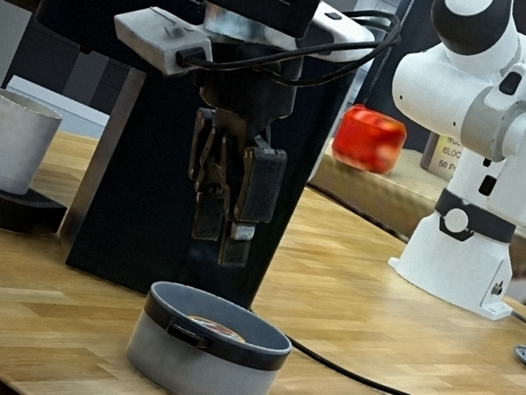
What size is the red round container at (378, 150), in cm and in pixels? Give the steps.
Physical span: about 11.9 cm
Edge pixels: (338, 128), (399, 153)
Apparent span = sqrt((399 - 338)^2 + (153 - 128)^2) = 66 px
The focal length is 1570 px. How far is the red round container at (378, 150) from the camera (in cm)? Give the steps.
Distance = focal length * physical span / apparent span = 1570 * 11.9 / 66 = 283.1 cm
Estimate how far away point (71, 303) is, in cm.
135.2
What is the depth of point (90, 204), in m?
1.46
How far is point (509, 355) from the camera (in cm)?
204.7
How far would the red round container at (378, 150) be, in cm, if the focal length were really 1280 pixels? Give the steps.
Distance = focal length * physical span / apparent span = 1280 * 11.9 / 66 = 230.8 cm
